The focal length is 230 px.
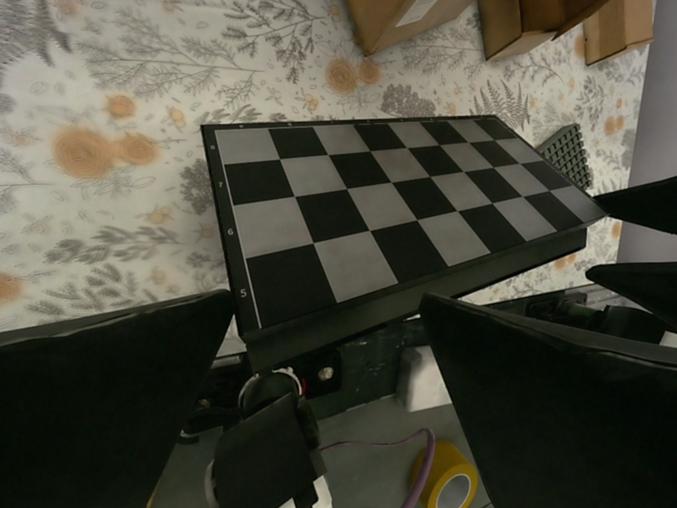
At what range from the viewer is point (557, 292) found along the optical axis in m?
0.52

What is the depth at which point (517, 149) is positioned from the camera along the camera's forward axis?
23.2 cm

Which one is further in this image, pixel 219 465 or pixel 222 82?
pixel 222 82

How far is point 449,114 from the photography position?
350 mm

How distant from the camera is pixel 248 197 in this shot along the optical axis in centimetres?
13.6

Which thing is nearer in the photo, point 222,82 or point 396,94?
point 222,82

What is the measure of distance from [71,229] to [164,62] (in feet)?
0.60

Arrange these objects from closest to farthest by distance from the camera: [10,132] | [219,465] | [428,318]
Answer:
1. [428,318]
2. [219,465]
3. [10,132]

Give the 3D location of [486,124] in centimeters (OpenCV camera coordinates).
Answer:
(15.8, -13.9, 24.9)

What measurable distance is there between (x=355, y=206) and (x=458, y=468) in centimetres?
50.3

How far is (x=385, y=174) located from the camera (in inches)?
6.75

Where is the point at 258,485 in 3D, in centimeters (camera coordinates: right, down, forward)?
(-5.7, 16.2, 16.2)

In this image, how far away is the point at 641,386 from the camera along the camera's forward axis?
0.03m

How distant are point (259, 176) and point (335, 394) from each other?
32.7 cm

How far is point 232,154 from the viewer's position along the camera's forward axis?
0.15 meters

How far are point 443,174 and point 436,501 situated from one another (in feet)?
1.70

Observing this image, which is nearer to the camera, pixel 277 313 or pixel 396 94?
pixel 277 313

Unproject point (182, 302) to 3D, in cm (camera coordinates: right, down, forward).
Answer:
(-5.0, 1.5, 7.3)

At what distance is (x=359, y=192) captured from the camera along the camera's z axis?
0.16 meters

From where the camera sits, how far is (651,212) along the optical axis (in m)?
0.20

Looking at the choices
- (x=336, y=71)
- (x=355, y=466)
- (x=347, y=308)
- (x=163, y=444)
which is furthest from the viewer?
(x=355, y=466)

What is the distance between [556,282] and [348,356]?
0.49m

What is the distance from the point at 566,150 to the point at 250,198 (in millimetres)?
559
